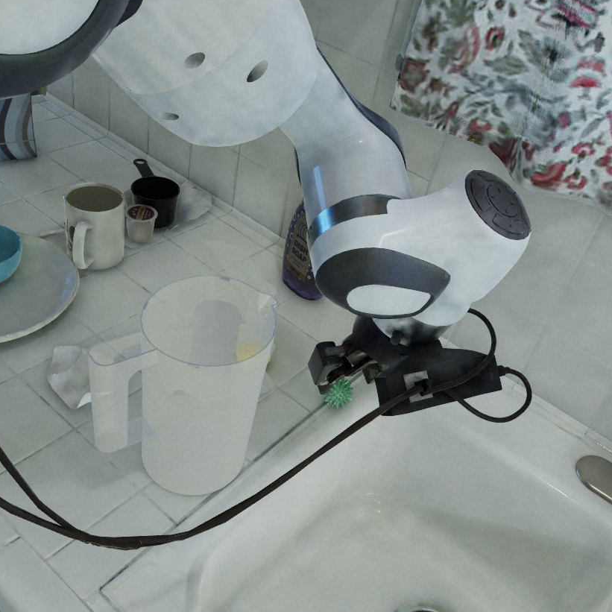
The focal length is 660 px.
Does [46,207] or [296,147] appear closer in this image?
[296,147]

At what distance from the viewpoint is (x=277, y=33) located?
335mm

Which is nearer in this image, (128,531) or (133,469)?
(128,531)

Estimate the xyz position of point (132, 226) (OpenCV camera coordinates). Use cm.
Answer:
(-26.5, -12.2, 101.2)

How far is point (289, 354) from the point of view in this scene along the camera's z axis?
0.904 metres

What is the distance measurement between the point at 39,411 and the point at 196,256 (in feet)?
1.213

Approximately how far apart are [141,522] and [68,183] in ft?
2.230

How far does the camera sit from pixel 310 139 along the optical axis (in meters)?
0.551

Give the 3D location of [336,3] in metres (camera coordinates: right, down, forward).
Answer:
(0.040, -0.397, 0.862)

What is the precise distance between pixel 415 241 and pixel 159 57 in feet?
0.862

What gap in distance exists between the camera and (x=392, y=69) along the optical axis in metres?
0.850

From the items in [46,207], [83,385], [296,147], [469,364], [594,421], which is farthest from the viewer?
[46,207]

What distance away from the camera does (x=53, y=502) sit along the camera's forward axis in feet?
2.210

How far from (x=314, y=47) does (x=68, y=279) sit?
63.5 cm

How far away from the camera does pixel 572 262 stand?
0.800 meters

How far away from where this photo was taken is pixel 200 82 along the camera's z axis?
33.0cm

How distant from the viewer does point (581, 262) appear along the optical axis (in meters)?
0.794
